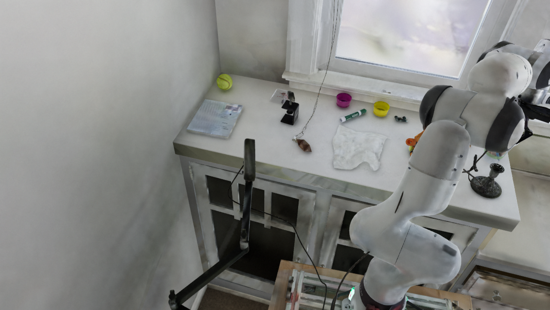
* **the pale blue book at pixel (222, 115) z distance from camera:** 1.48 meters.
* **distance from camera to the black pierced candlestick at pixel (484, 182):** 1.25 meters.
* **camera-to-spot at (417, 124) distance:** 1.49 meters.
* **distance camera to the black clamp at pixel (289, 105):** 1.44 meters.
